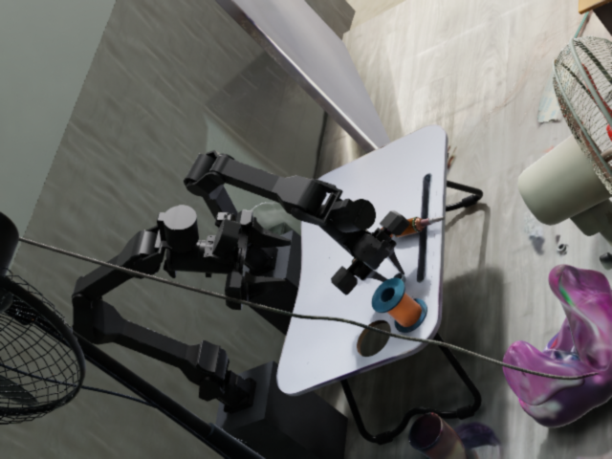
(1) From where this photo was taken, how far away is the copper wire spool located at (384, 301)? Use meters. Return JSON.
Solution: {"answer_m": 2.14}
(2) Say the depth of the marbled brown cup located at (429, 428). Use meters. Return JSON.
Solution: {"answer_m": 2.21}
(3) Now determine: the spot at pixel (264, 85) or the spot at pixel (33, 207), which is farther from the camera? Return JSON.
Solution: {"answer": "spot at pixel (264, 85)"}
